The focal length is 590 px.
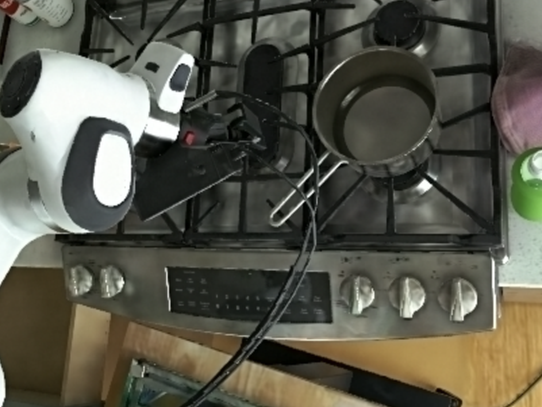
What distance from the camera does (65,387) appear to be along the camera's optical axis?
3.805 feet

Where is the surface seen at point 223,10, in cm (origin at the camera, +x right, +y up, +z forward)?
(-9.4, 38.2, 115.5)

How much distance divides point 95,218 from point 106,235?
0.525m

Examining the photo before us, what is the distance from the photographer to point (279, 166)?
1.036 meters

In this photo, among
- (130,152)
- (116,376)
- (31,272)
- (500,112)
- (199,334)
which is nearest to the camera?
(130,152)

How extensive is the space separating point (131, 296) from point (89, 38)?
21.50 inches

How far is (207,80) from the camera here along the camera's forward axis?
1.079 m

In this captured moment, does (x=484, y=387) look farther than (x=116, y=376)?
Yes

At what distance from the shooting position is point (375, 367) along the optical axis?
176.2cm

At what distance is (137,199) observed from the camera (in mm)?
675

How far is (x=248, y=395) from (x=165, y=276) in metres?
0.285

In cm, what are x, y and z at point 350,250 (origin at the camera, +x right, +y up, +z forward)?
(12.1, -7.3, 92.0)

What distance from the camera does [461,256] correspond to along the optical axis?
2.770 feet

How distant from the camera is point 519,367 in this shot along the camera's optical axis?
163.3 cm

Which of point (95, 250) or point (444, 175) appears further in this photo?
point (95, 250)

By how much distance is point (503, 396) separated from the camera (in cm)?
163.2

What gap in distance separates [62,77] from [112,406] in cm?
87.4

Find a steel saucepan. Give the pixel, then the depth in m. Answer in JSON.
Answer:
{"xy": [380, 93], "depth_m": 0.916}
